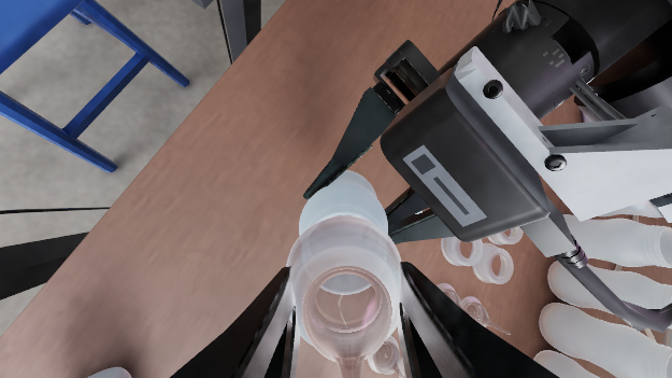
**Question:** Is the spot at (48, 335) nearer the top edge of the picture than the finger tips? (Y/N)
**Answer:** N.

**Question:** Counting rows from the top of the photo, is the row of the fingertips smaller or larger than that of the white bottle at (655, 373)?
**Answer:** The row number is smaller for the fingertips.

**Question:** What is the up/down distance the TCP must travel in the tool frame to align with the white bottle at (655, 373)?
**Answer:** About 18.2 cm down.

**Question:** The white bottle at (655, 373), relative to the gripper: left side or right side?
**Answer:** Looks like right.

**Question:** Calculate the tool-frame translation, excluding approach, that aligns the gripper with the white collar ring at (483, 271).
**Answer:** It's 16.2 cm right and 15.1 cm down.

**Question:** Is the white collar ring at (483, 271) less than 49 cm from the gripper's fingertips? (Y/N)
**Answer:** Y

